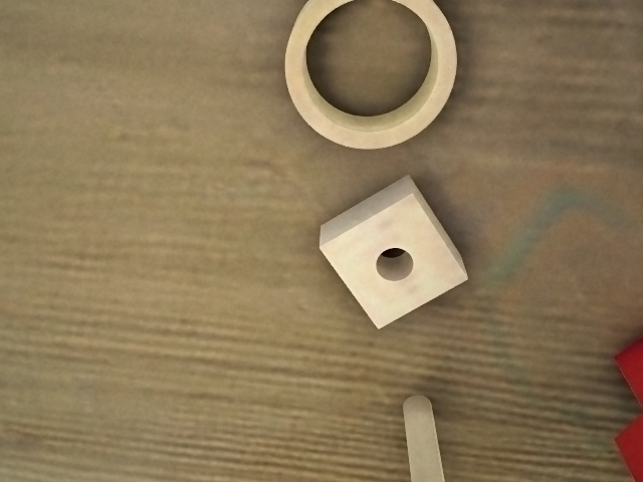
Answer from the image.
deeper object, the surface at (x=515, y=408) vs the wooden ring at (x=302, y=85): the surface at (x=515, y=408)
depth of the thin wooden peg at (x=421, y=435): 22.0 cm
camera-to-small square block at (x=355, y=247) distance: 20.1 cm
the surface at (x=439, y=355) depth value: 23.2 cm
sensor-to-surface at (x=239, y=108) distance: 20.1 cm
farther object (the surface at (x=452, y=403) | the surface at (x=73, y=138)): the surface at (x=452, y=403)
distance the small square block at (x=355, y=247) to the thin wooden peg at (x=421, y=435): 6.0 cm
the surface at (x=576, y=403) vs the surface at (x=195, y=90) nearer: the surface at (x=195, y=90)
